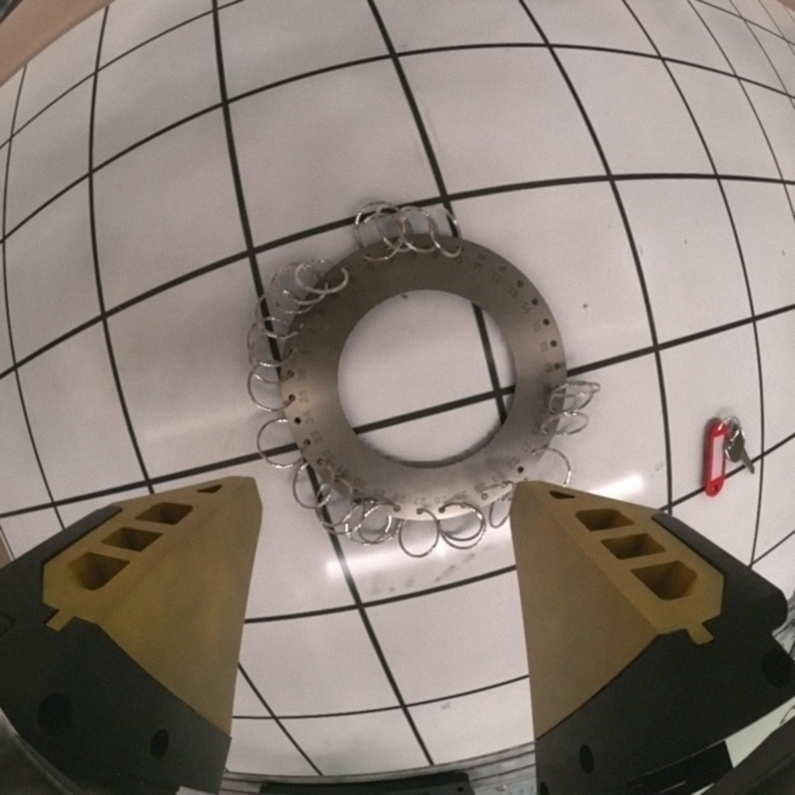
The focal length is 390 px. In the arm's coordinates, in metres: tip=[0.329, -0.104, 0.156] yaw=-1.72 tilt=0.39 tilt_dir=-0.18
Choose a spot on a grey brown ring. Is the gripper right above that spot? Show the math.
Grey brown ring: pixel (523, 416)
Going straight down, the gripper lands at: (387, 425)
Error right in the image ≈ 0.067 m
Error up in the image ≈ 0.005 m
Image right, in the arm's axes = (cos(yaw), sin(yaw)) = (cos(-1.72), sin(-1.72)) = (-0.149, -0.989)
Image up, in the arm's axes = (-sin(yaw), cos(yaw)) = (0.989, -0.149)
Move = error right · image right + error up · image up = 0.067 · (-0.149, -0.989) + 0.005 · (0.989, -0.149) = (-0.005, -0.067) m
New position = tip + move = (0.329, -0.104) + (-0.005, -0.067) = (0.324, -0.171) m
Distance to move = √((-0.005)² + (-0.067)²) = 0.067 m
Lined up (within 0.02 m)? 0.067 ≥ 0.02, so no
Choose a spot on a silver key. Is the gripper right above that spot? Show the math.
Silver key: pixel (715, 438)
Going straight down, the gripper lands at: (387, 425)
Error right in the image ≈ 0.205 m
Error up in the image ≈ -0.010 m
Image right, in the arm's axes = (cos(yaw), sin(yaw)) = (cos(-1.72), sin(-1.72)) = (-0.149, -0.989)
Image up, in the arm's axes = (-sin(yaw), cos(yaw)) = (0.989, -0.149)
Move = error right · image right + error up · image up = 0.205 · (-0.149, -0.989) + (-0.010) · (0.989, -0.149) = (-0.040, -0.201) m
New position = tip + move = (0.329, -0.104) + (-0.040, -0.201) = (0.289, -0.305) m
Distance to move = √((-0.040)² + (-0.201)²) = 0.205 m
Lined up (within 0.02 m)? 0.205 ≥ 0.02, so no
